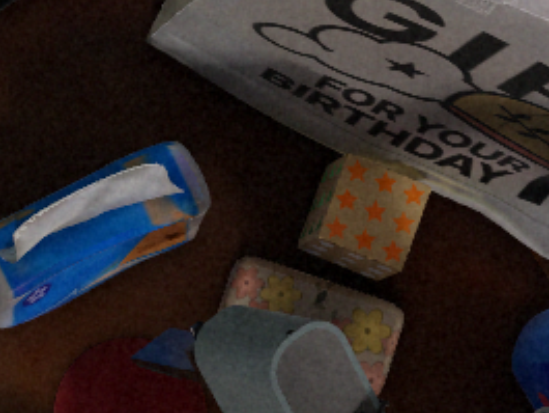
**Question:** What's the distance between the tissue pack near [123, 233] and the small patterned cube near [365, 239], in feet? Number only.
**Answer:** 0.5

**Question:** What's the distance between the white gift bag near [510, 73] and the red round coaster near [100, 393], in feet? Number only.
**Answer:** 1.1

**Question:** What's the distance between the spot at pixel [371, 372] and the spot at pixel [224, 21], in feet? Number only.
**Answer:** 0.8

